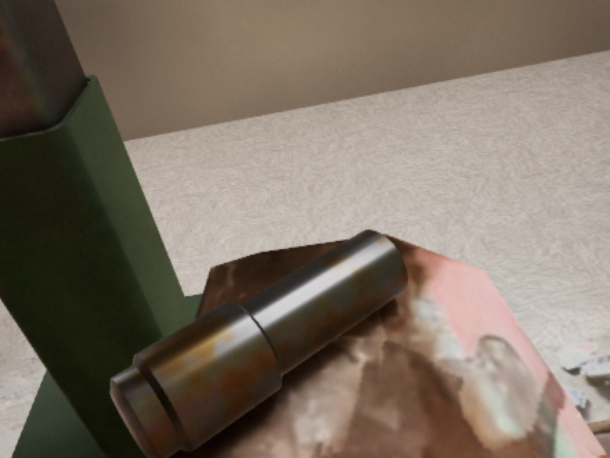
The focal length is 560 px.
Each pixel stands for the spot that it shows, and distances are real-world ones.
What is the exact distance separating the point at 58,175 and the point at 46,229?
6.4 centimetres

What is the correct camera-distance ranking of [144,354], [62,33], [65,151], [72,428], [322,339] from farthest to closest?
[72,428] > [62,33] > [65,151] > [322,339] > [144,354]

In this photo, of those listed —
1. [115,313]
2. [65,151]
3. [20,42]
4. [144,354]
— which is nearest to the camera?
[144,354]

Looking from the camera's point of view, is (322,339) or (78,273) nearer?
(322,339)

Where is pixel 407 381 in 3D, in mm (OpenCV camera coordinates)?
(34, 51, 184)

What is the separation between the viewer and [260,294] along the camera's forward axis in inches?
7.38

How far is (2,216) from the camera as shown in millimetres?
530

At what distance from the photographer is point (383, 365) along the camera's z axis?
191 mm

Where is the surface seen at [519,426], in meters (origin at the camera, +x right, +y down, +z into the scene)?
(0.064, 0.059, 0.164)

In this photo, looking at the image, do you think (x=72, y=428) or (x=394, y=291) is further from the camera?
(x=72, y=428)

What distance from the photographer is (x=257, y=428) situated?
17.9 cm

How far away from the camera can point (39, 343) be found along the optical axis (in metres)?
0.62

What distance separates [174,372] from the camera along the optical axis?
15.9 centimetres

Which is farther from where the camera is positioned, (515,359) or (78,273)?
(78,273)

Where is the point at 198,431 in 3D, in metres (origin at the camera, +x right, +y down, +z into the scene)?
(-0.031, 0.058, 0.160)

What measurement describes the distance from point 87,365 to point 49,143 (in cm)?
28.3

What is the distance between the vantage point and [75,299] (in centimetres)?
59.3

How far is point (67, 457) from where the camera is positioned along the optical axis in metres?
0.87

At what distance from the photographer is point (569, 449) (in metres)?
0.16

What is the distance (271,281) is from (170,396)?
89 mm

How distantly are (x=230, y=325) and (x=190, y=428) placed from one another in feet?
0.10

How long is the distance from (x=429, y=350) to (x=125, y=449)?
2.184 ft
